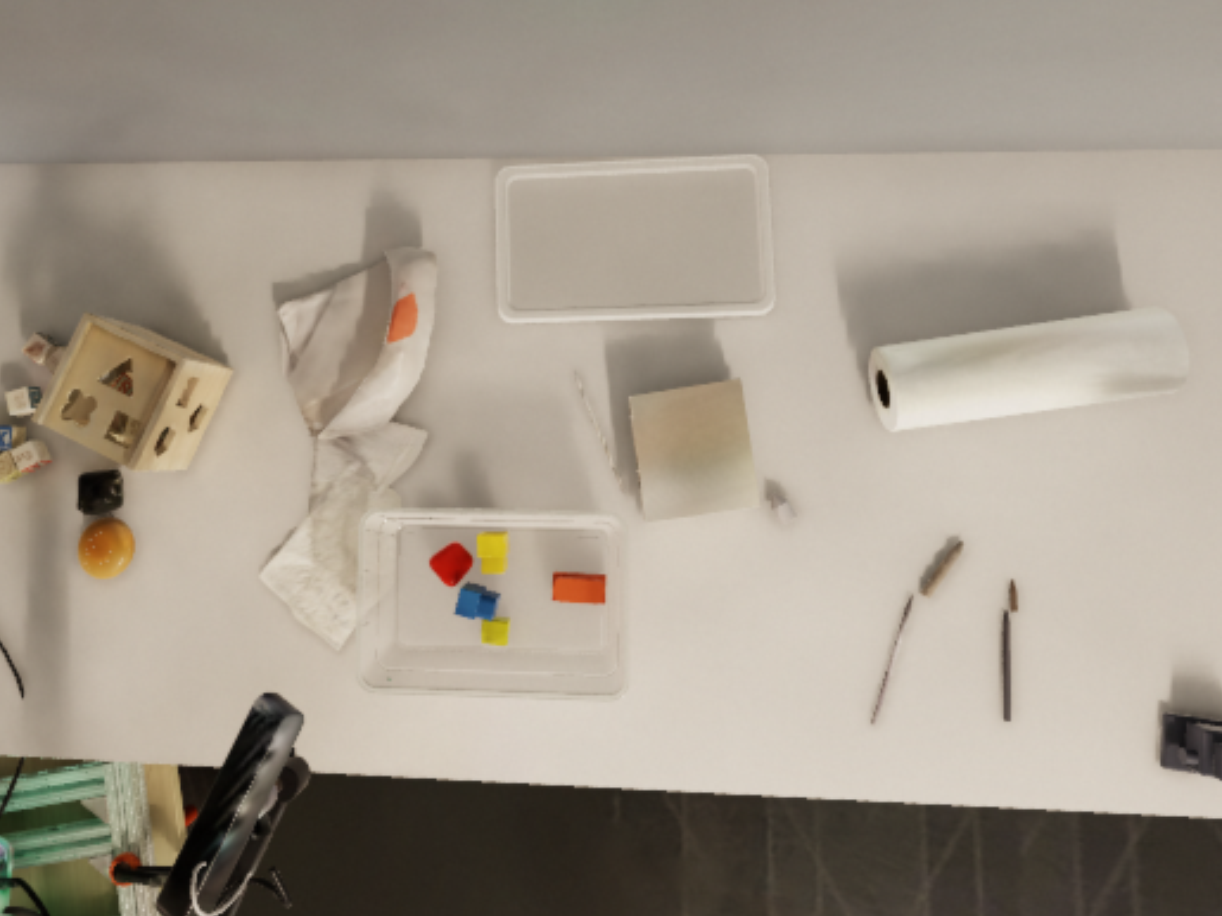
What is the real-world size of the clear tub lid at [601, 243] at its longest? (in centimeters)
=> Probably 33.8 centimeters.
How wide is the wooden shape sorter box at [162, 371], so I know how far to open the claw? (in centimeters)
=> Probably around 19.2 centimeters.
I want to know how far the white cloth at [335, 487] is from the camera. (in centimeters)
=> 122.3 centimeters or so.
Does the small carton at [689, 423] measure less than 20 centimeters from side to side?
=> Yes
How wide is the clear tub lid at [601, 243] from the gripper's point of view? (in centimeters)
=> About 20.1 centimeters across.
